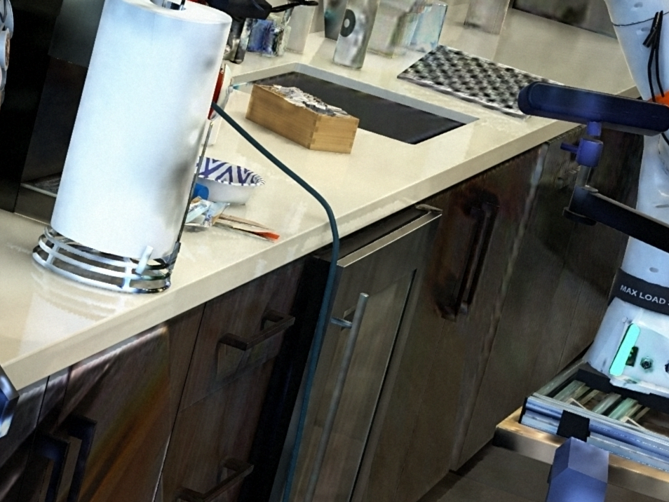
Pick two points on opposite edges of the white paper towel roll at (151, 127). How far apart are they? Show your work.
True size ≈ 14.7 cm
Opposite edges: (78, 109), (201, 140)
Size in the image = √((201 - 78)² + (140 - 109)²) = 127 px
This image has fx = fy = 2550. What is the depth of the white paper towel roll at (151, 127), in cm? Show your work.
Distance from the camera = focal length × true size / size in the image = 2550 × 14.7 / 127 = 295.2 cm
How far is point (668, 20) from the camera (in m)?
3.33
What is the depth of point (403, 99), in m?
4.96
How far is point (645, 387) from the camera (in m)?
3.41
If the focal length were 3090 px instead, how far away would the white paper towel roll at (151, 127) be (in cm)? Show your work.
Distance from the camera = focal length × true size / size in the image = 3090 × 14.7 / 127 = 357.7 cm
